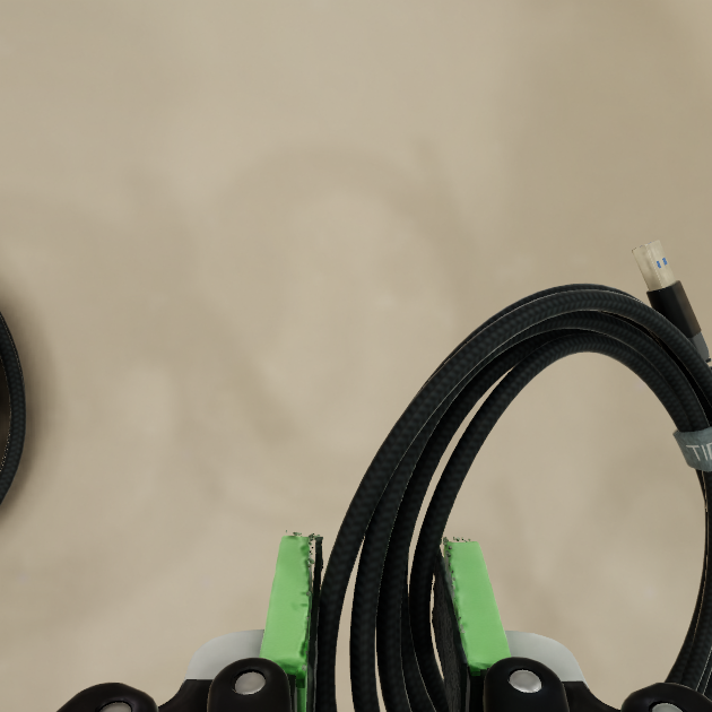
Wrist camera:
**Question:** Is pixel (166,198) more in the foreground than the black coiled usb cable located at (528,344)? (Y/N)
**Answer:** N

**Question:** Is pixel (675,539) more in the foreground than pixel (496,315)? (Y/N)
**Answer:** N

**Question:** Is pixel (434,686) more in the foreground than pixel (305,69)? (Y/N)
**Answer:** Y

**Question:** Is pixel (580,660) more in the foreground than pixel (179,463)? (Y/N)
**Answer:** N

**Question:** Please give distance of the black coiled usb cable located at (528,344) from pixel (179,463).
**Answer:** about 0.146 metres

